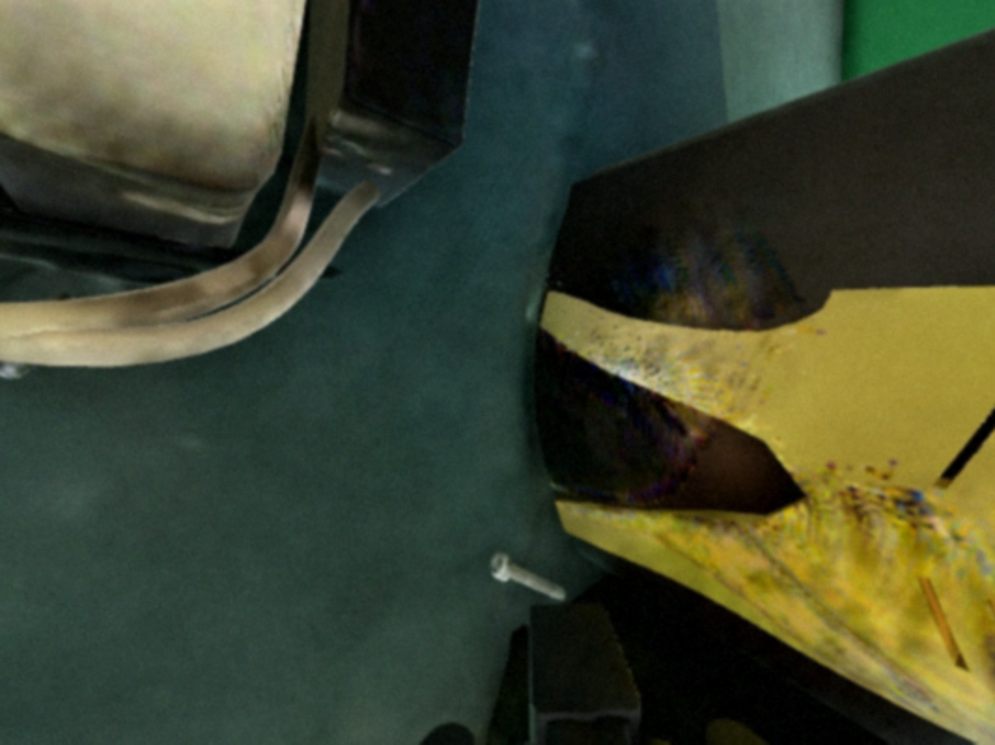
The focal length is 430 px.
Input: Along the line the hand is pointing, how far ahead of the fingertips does the spot at pixel (480,583) lie?
Output: 0.03 meters
Input: left or right of the gripper, the spot at pixel (480,583)?
a. left
b. right
Output: a
Input: Up or down in the image to point at the spot at pixel (969,19)?
a. up
b. down
Output: a
Input: Check whether the end effector's approach axis comes within 0.038 meters of the spot at pixel (587,467).
a. Yes
b. No
Output: a
Input: if the hand moves 0.13 meters straight ahead, does it still fall short of the spot at pixel (969,19)
a. No
b. Yes
Output: a
Input: Need the left-right offset of the spot at pixel (969,19) wrt the fingertips.
a. 0.15 meters left
b. 0.15 meters right
Output: b
